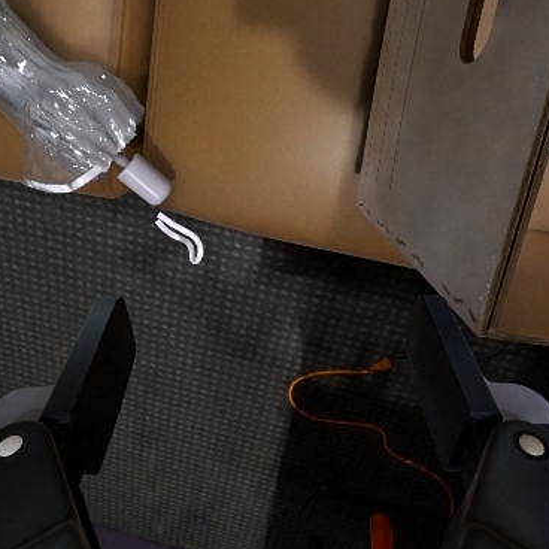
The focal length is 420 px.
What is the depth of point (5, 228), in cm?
113.7
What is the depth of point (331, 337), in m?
1.122
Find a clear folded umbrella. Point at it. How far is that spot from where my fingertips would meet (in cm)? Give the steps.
Where the fingertips would meet: pixel (271, 299), depth ≈ 12.7 cm
Clear folded umbrella: pixel (51, 123), depth ≈ 41.7 cm
Ahead = object depth - fingertip depth = 41.7 - 12.7 = 29.0 cm
Right of the fingertips ≈ -21.7 cm
Down from the fingertips ≈ -14.4 cm
Distance = √(ahead² + right² + down²) = √(29.0² + (-21.7)² + (-14.4)²) = 39.0 cm
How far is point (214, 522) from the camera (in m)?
1.556
